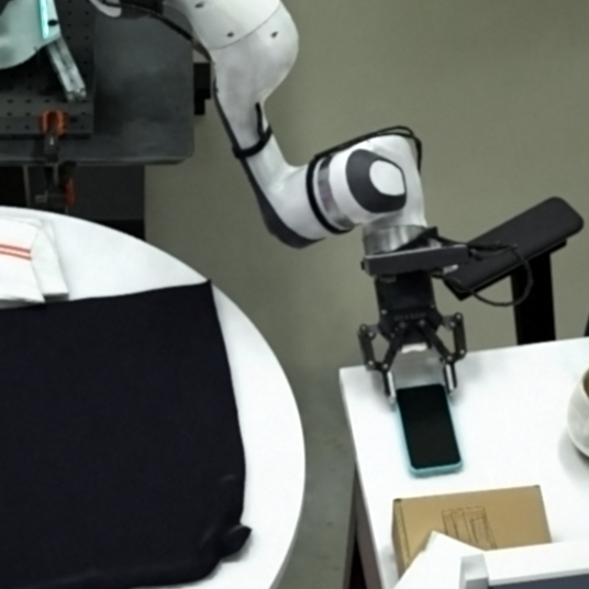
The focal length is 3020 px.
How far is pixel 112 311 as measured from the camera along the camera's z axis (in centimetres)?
398.6

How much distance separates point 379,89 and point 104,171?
620 millimetres

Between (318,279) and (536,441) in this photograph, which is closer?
(536,441)

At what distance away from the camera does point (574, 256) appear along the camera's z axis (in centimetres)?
507.8

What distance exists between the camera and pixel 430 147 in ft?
17.23

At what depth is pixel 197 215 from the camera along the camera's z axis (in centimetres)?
514.1

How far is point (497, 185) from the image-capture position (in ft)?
17.03

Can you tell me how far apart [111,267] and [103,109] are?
0.27 meters

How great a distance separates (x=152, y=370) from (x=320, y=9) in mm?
1707

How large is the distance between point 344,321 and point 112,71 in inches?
34.56

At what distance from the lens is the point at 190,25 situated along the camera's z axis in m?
4.32

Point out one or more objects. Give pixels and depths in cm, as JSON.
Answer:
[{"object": "phone", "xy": [421, 426], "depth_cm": 384.9}]

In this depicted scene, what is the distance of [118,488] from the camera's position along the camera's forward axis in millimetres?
3784

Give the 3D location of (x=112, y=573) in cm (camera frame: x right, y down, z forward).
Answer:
(-22.3, 34.1, 368.9)

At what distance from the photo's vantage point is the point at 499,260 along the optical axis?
414.2 centimetres

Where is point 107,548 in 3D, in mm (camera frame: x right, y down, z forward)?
(-231, 314, 3720)
